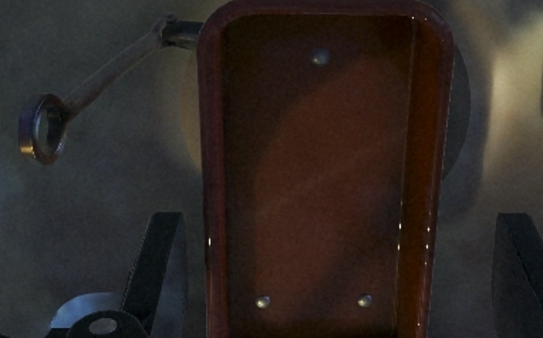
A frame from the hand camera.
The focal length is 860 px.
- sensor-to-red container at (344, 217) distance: 20 centimetres
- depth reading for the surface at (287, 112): 19 centimetres
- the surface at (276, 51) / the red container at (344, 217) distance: 4 centimetres
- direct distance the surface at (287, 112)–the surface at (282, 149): 1 centimetre
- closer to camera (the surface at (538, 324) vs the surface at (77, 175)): the surface at (538, 324)
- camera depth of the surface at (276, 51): 18 centimetres
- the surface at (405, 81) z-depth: 18 centimetres
